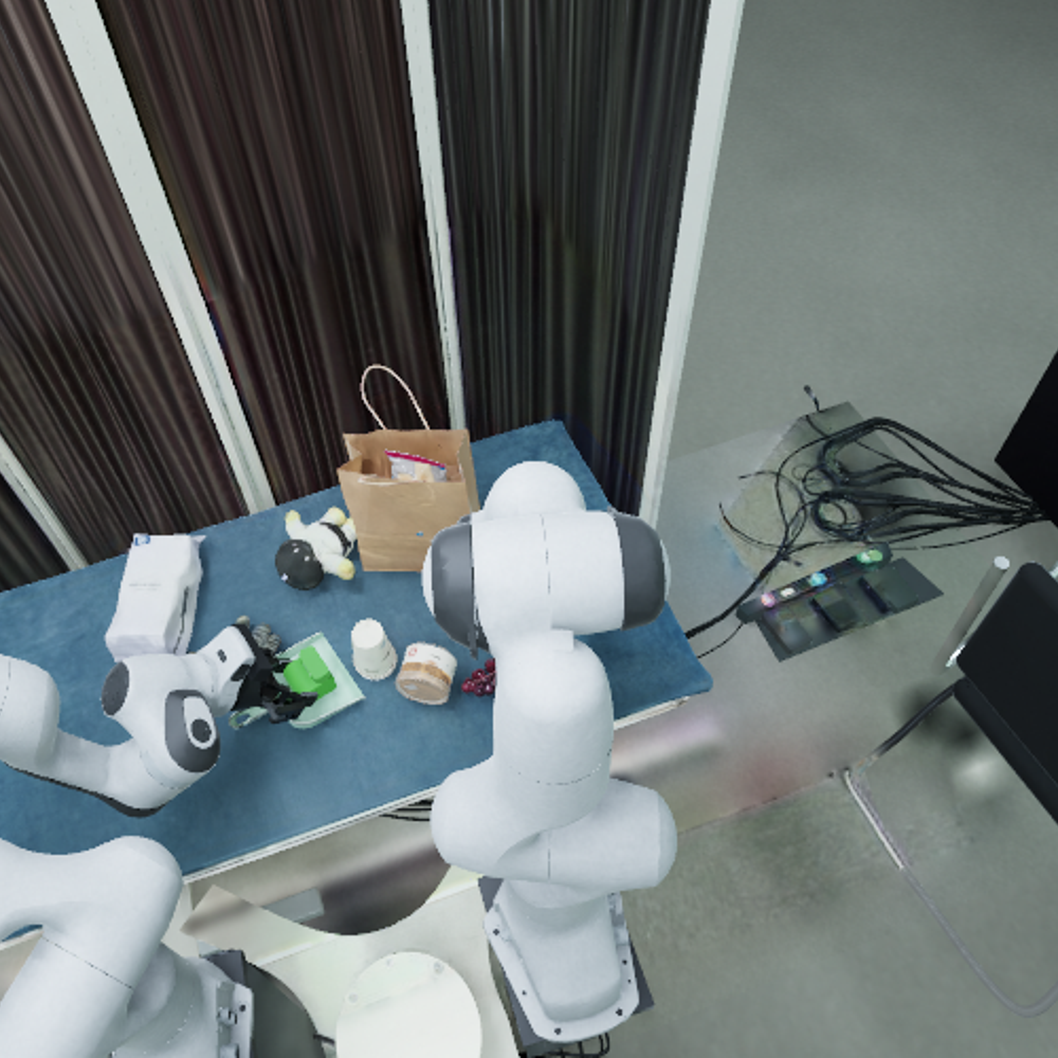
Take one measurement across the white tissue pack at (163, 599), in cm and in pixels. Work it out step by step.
Actual size ≈ 13.1 cm
Opposite edges: (121, 592), (196, 605)
Size in the image = sqrt((196 - 121)^2 + (605 - 592)^2) = 76 px
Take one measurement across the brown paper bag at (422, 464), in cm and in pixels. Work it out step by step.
Actual size ≈ 21.4 cm
Opposite edges: (338, 477), (471, 457)
Size in the image = sqrt((471 - 338)^2 + (477 - 457)^2) = 134 px
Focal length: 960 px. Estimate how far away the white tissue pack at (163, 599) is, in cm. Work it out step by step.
Distance = focal length * actual size / size in the image = 960 * 13.1 / 76 = 165.5 cm
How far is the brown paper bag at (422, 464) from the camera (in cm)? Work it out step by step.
Distance = focal length * actual size / size in the image = 960 * 21.4 / 134 = 153.3 cm
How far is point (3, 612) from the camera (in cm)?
169.5
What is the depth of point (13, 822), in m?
1.453
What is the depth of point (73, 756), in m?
1.227
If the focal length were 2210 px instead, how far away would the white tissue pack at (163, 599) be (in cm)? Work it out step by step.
Distance = focal length * actual size / size in the image = 2210 * 13.1 / 76 = 380.9 cm
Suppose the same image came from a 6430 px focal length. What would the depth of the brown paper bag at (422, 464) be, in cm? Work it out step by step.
Distance = focal length * actual size / size in the image = 6430 * 21.4 / 134 = 1026.9 cm
